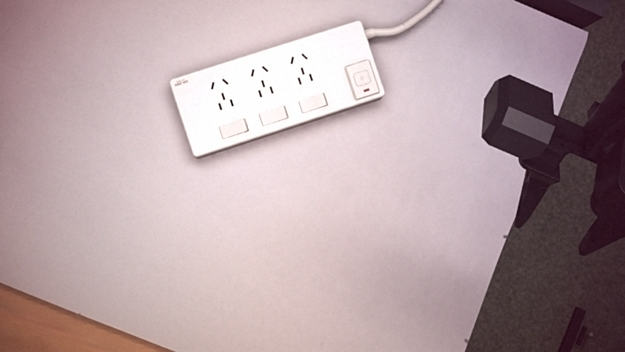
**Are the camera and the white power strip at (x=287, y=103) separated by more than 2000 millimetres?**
Nope

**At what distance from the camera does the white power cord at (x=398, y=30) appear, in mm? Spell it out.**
Eight hundred fifteen millimetres

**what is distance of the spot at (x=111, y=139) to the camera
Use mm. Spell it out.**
Eight hundred three millimetres

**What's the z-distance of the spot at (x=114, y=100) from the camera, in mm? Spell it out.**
Eight hundred five millimetres

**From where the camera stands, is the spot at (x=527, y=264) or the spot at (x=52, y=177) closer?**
The spot at (x=52, y=177)

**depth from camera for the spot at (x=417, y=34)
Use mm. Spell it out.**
Eight hundred thirty-three millimetres

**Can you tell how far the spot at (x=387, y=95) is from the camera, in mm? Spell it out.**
Eight hundred twenty-eight millimetres

